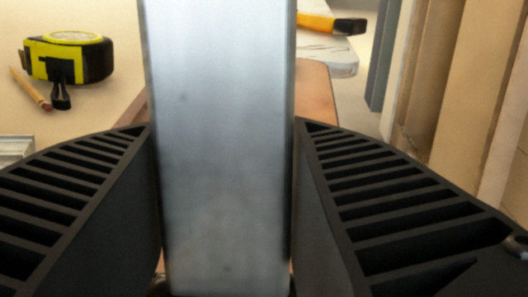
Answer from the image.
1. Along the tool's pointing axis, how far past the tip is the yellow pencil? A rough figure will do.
About 37 cm.
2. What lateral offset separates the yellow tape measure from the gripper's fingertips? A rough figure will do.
Left: 18 cm.
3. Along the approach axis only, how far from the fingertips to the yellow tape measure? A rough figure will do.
About 35 cm.
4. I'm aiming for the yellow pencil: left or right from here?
Left.
